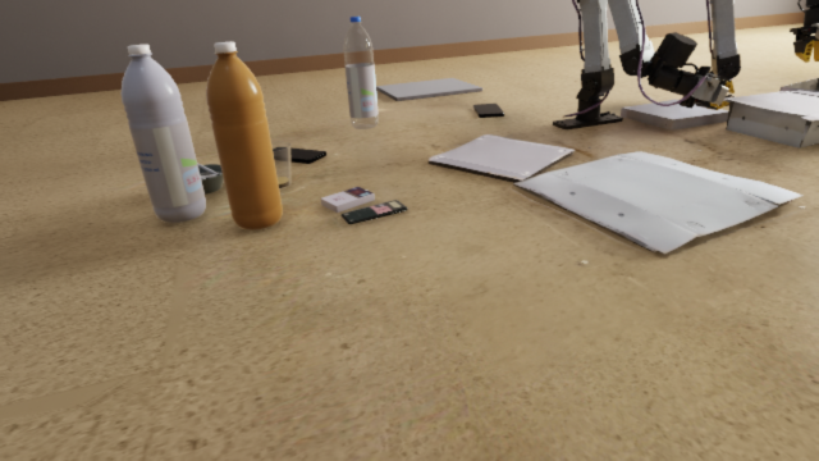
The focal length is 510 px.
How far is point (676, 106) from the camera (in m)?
1.503
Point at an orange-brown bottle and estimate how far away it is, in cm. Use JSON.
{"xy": [233, 104], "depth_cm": 81.7}
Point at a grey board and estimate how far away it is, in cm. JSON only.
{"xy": [389, 90], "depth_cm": 207.1}
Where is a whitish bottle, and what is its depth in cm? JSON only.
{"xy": [160, 138], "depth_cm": 89.2}
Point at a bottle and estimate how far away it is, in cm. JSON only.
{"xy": [360, 63], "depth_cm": 146.6}
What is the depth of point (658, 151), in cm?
121.7
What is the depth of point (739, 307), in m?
0.636
